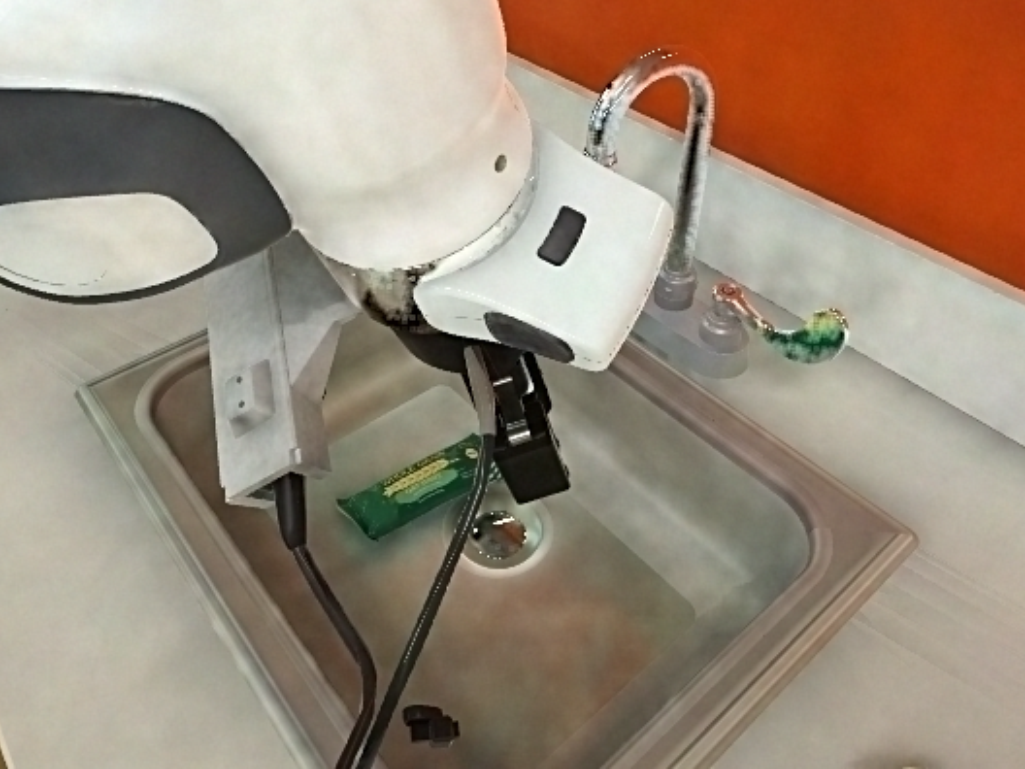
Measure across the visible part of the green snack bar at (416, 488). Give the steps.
Real span ≈ 3.9 cm
Edges: (407, 468), (428, 512)
Span in pixels = √((428 - 407)² + (512 - 468)²) = 49 px
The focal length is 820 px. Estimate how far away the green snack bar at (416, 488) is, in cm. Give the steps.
Depth = focal length · real span / span in pixels = 820 · 3.9 / 49 = 65.3 cm
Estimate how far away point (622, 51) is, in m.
0.735
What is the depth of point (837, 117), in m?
0.598
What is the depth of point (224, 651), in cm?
45.9
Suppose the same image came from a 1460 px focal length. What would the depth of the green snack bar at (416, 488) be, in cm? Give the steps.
Depth = focal length · real span / span in pixels = 1460 · 3.9 / 49 = 116.2 cm
